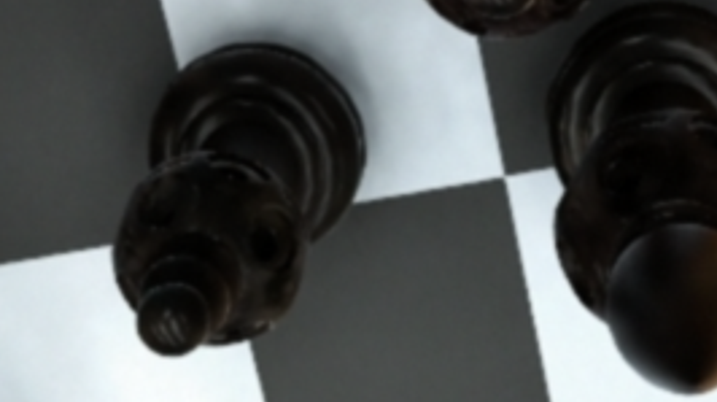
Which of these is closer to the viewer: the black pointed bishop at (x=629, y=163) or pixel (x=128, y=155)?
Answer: black pointed bishop at (x=629, y=163)
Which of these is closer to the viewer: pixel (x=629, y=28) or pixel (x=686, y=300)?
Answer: pixel (x=686, y=300)
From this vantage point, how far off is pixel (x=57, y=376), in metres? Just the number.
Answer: 0.281
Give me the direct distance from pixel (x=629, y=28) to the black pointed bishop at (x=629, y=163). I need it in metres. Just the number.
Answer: 0.041
